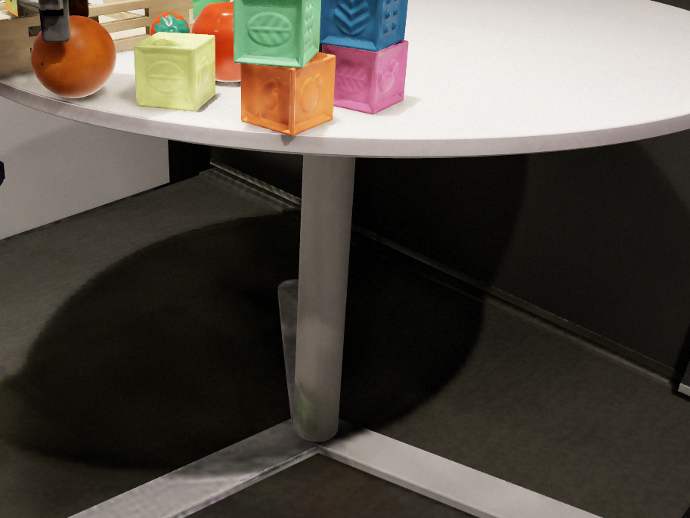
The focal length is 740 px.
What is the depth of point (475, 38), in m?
0.89
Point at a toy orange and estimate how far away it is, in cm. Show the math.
Location: (51, 63)
Edges: (36, 77), (112, 39)
Apparent span = sqrt((112 - 36)**2 + (77 - 39)**2) = 85 px
Physical span ~ 7.2 cm
Distance from the camera = focal length * physical span / apparent span = 740 * 7.2 / 85 = 62.7 cm
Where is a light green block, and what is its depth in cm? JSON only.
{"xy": [183, 70], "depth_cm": 61.6}
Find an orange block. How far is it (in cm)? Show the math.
Location: (270, 94)
Edges: (241, 95), (333, 93)
Apparent span = sqrt((333 - 241)**2 + (95 - 93)**2) = 92 px
Physical span ~ 7.4 cm
Distance from the camera = focal length * physical span / apparent span = 740 * 7.4 / 92 = 59.5 cm
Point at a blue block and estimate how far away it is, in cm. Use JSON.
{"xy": [346, 10], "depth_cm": 60.2}
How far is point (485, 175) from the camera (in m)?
1.66
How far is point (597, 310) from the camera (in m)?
1.54
